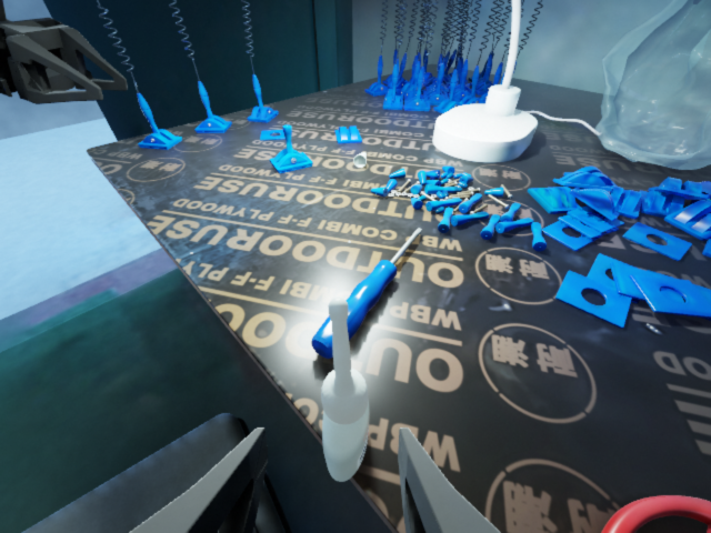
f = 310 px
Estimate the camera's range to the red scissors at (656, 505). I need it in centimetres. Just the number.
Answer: 13
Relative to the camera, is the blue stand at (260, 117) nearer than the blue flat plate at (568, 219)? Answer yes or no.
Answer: No.
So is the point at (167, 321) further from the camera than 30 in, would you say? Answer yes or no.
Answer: Yes.
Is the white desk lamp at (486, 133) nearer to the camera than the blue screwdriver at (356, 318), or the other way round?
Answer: blue screwdriver
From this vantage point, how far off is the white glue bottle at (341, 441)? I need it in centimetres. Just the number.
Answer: 12
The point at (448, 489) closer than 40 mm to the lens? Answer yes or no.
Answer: No.
